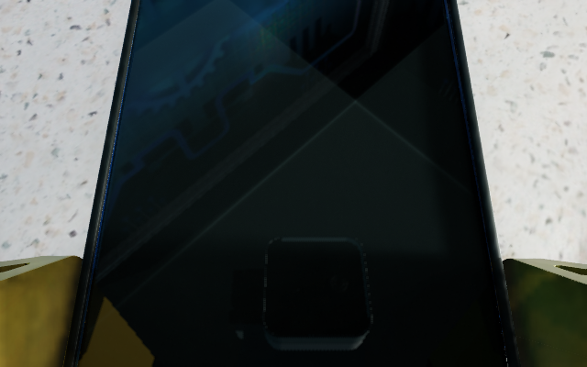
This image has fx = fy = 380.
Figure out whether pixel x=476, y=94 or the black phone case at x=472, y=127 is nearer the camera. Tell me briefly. The black phone case at x=472, y=127 is nearer.
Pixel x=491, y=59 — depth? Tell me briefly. It's roughly 140mm from the lens.
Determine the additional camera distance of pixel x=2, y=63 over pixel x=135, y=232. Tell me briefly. Approximately 66mm.
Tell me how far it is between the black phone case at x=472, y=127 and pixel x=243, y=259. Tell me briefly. Estimated: 50mm.
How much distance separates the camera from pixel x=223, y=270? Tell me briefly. 67mm, roughly.
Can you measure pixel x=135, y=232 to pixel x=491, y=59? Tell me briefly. It's about 135mm.
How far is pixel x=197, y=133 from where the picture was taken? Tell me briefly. Depth: 76mm.
